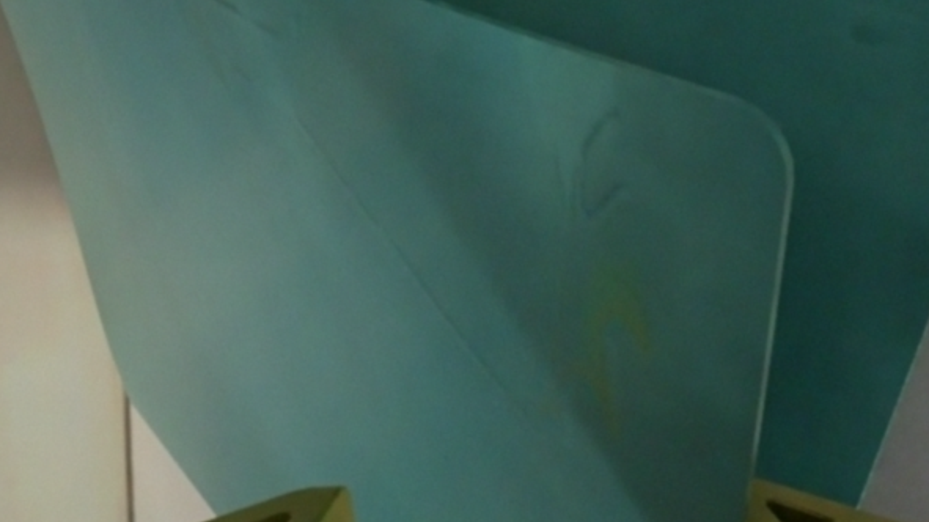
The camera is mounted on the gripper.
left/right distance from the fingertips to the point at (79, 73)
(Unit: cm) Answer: 12.2 to the left
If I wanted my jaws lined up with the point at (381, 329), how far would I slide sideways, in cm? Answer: 2.4 to the left
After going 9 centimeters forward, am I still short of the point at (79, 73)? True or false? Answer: true
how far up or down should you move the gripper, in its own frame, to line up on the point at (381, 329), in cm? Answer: 0.3 up
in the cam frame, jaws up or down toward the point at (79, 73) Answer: up
